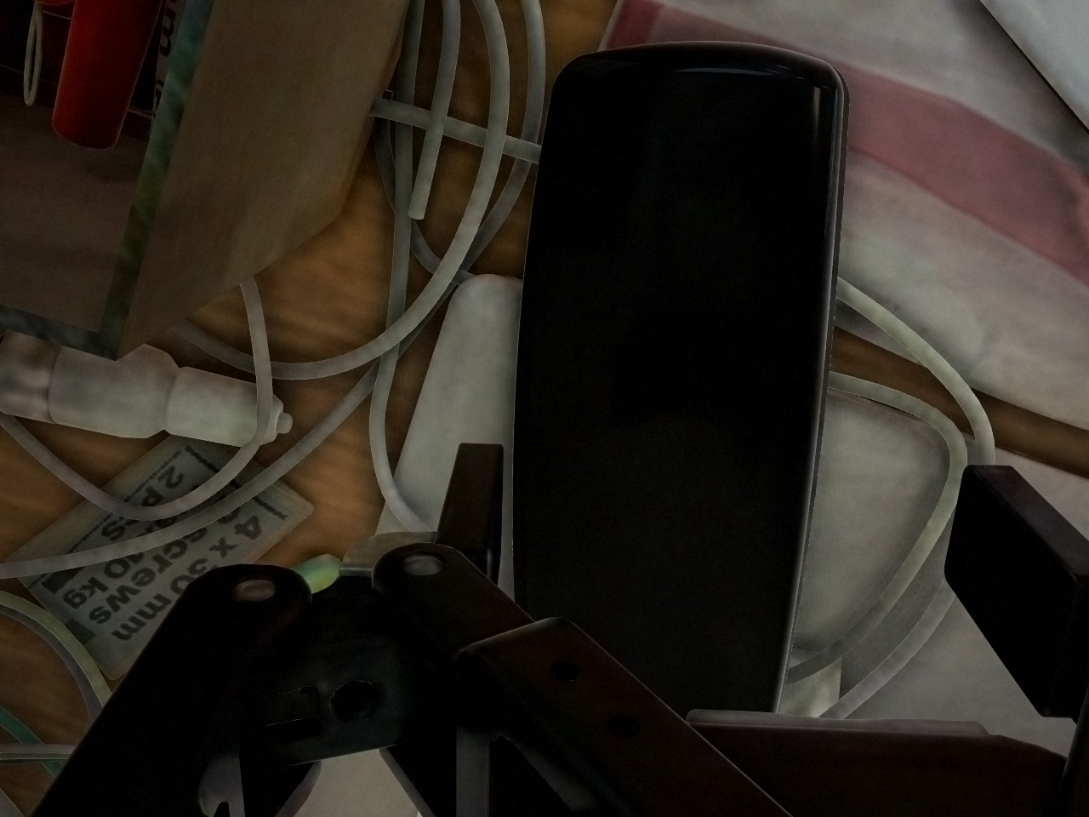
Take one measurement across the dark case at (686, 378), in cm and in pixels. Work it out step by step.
Physical size: about 6.2 cm
Edge pixels: (516, 363), (826, 391)
Apparent size = sqrt((826 - 516)^2 + (391 - 363)^2) = 311 px
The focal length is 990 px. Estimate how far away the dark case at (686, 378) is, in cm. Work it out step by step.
Distance from the camera = focal length * physical size / apparent size = 990 * 6.2 / 311 = 19.7 cm
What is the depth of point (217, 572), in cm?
11.3
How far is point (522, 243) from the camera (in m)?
0.225
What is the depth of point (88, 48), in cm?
15.9
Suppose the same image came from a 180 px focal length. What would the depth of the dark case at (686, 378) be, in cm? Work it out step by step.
Distance from the camera = focal length * physical size / apparent size = 180 * 6.2 / 311 = 3.6 cm
